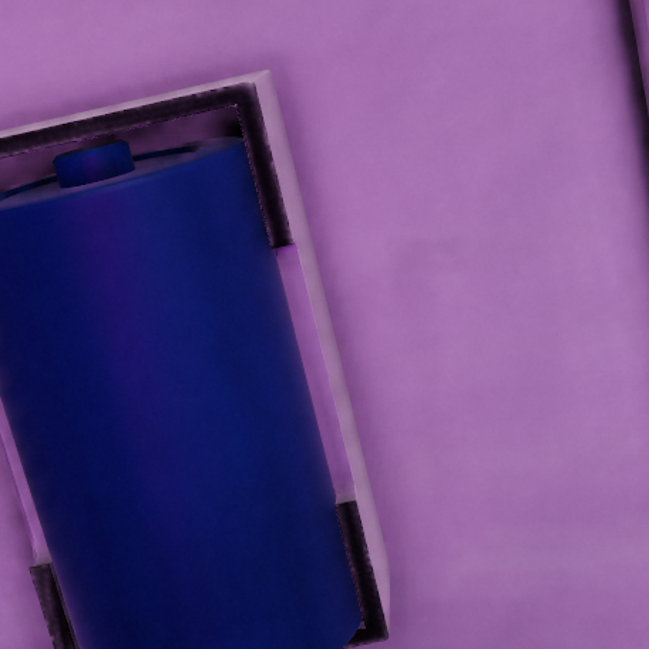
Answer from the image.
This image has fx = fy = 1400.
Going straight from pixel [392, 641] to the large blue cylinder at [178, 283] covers 6.7 cm.
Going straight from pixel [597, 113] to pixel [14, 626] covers 10.1 cm.
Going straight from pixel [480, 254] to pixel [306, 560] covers 4.5 cm.
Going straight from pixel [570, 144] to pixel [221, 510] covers 6.2 cm.
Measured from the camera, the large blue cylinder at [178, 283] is 14.2 cm away.
